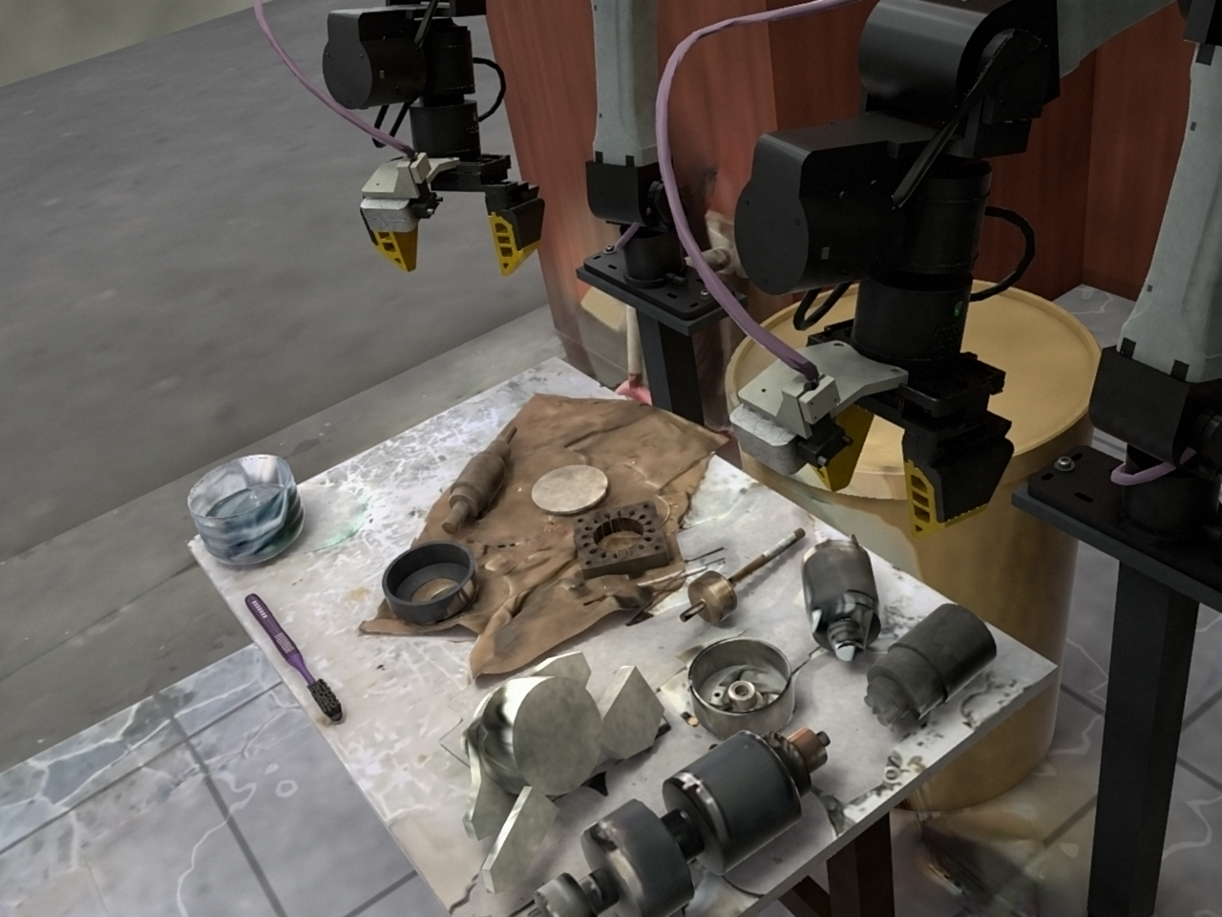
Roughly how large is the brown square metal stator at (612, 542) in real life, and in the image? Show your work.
Actual span ≈ 6.8 cm
Opposite edges: (577, 550), (662, 532)
Span in pixels = √((662 - 577)² + (550 - 532)²) = 87 px
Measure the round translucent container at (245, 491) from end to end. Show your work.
Actual span ≈ 8.8 cm
Opposite edges: (198, 530), (297, 490)
Span in pixels = √((297 - 198)² + (530 - 490)²) = 107 px
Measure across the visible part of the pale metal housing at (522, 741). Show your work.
Actual span ≈ 7.9 cm
Opposite edges: (481, 702), (572, 789)
Span in pixels = √((572 - 481)² + (789 - 702)²) = 126 px
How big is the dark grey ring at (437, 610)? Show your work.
Actual span ≈ 7.3 cm
Opposite edges: (385, 598), (477, 567)
Span in pixels = √((477 - 385)² + (598 - 567)²) = 97 px
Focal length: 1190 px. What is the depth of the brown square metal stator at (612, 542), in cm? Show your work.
Distance from the camera = focal length × actual span / span in pixels = 1190 × 6.8 / 87 = 93.0 cm
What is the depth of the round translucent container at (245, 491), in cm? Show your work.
Distance from the camera = focal length × actual span / span in pixels = 1190 × 8.8 / 107 = 97.9 cm
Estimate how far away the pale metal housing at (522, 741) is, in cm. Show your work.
Distance from the camera = focal length × actual span / span in pixels = 1190 × 7.9 / 126 = 74.6 cm
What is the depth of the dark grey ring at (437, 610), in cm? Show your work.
Distance from the camera = focal length × actual span / span in pixels = 1190 × 7.3 / 97 = 89.6 cm
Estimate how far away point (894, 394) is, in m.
0.609
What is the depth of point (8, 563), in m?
2.055
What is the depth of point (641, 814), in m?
0.666
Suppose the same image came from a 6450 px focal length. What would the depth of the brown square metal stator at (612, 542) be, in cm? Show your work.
Distance from the camera = focal length × actual span / span in pixels = 6450 × 6.8 / 87 = 504.1 cm
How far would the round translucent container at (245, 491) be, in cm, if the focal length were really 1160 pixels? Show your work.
Distance from the camera = focal length × actual span / span in pixels = 1160 × 8.8 / 107 = 95.4 cm
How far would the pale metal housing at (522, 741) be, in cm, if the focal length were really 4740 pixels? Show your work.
Distance from the camera = focal length × actual span / span in pixels = 4740 × 7.9 / 126 = 297.2 cm
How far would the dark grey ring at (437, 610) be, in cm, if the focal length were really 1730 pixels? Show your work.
Distance from the camera = focal length × actual span / span in pixels = 1730 × 7.3 / 97 = 130.2 cm
